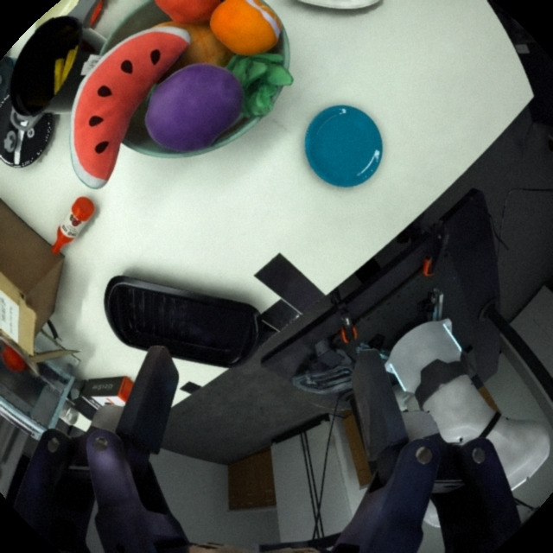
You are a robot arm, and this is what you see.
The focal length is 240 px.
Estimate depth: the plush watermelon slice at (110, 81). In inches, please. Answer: Roughly 3.7 in.
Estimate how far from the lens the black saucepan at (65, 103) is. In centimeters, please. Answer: I'd estimate 13.3 cm.
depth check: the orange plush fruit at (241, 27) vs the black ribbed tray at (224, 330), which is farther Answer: That's the black ribbed tray.
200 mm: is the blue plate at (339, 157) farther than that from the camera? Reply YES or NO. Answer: YES
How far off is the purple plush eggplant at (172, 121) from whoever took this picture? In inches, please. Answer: Depth: 4.8 in.
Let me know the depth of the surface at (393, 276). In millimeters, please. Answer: That's 416 mm.
